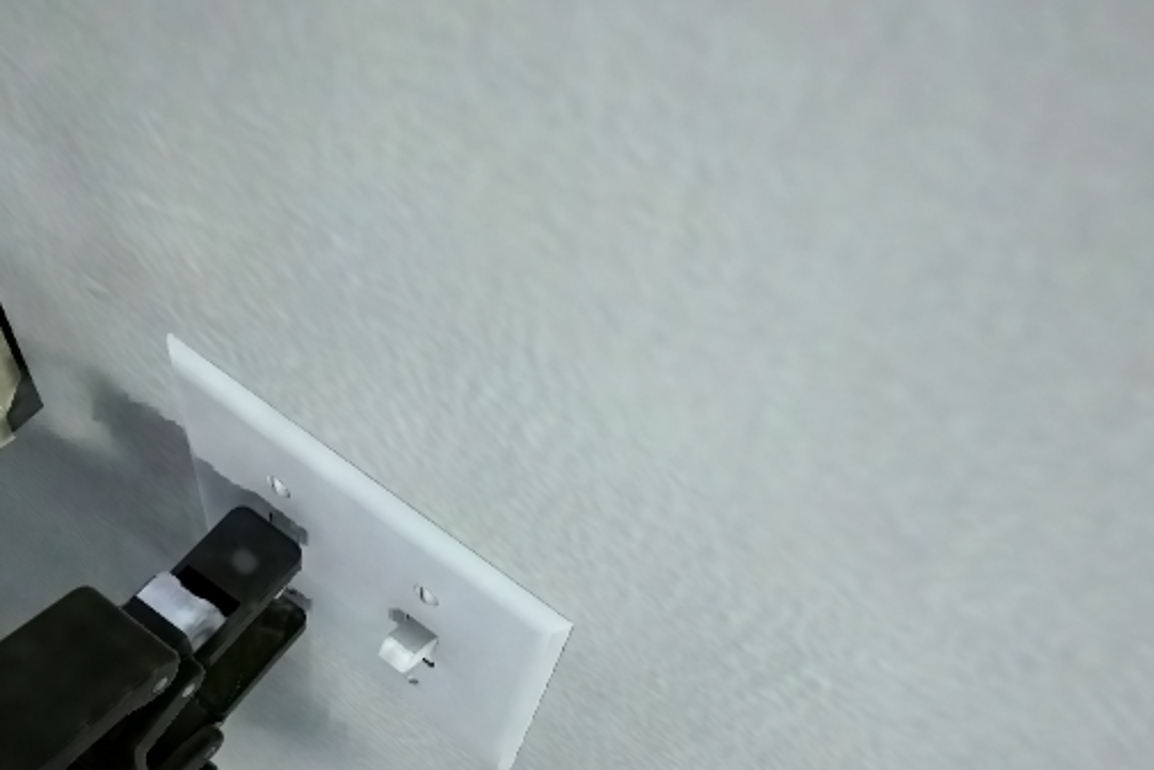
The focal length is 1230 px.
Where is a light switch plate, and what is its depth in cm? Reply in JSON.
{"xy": [343, 508], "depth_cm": 28.6}
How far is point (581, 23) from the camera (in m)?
0.143
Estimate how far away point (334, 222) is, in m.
0.207
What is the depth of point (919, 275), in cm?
14.0
